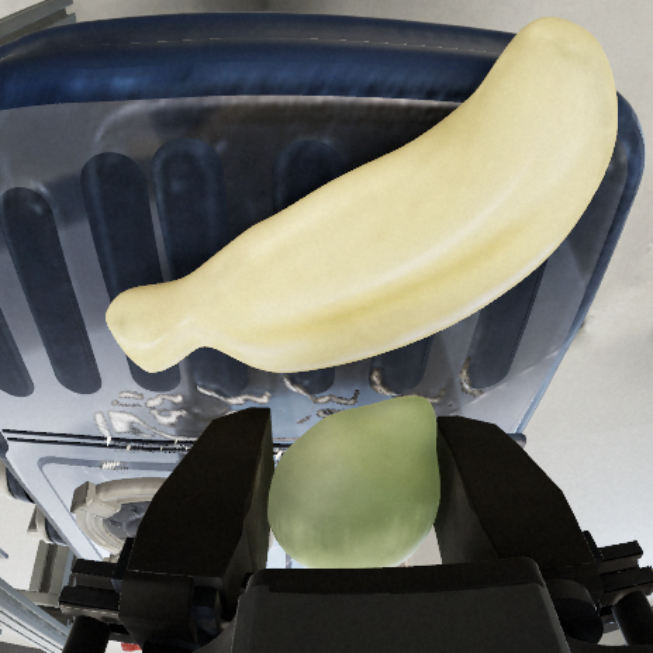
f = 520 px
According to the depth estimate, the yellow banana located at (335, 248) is 8.1 centimetres from the camera.
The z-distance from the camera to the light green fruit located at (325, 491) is 9.1 centimetres.
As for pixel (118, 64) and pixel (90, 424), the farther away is pixel (90, 424).
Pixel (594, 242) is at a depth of 11.2 centimetres.
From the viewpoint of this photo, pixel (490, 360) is 13.7 centimetres away.
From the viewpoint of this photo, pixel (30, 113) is 8.4 centimetres away.
